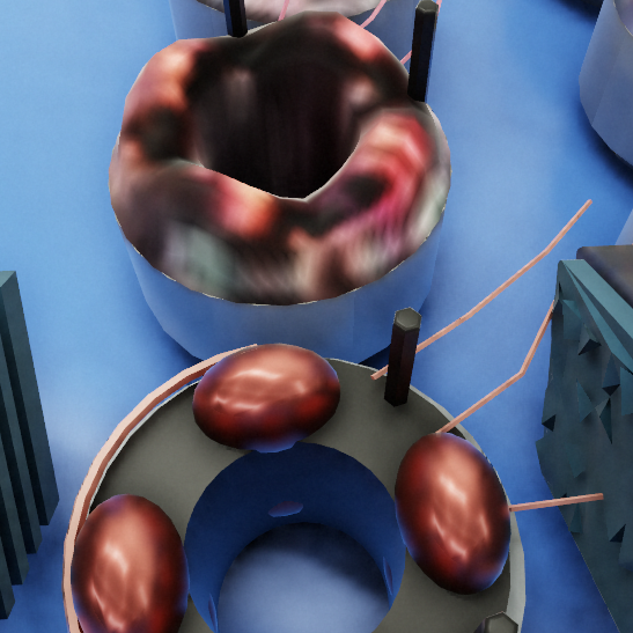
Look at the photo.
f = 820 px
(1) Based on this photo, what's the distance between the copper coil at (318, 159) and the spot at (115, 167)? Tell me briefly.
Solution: Looks like 24 mm.
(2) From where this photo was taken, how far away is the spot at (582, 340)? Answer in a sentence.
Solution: I'd estimate 64 mm.
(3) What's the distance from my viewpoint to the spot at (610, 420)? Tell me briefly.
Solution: Roughly 61 mm from the viewpoint.
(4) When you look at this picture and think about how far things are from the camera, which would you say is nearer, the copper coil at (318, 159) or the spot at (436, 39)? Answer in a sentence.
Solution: That would be the copper coil at (318, 159).
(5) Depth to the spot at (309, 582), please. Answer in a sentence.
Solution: It's about 83 mm away.
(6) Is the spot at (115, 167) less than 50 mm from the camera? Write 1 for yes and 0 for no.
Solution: 0
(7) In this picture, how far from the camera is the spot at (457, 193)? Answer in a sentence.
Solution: It's roughly 108 mm from the lens.
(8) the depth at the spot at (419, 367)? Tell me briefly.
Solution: 95 mm or so.
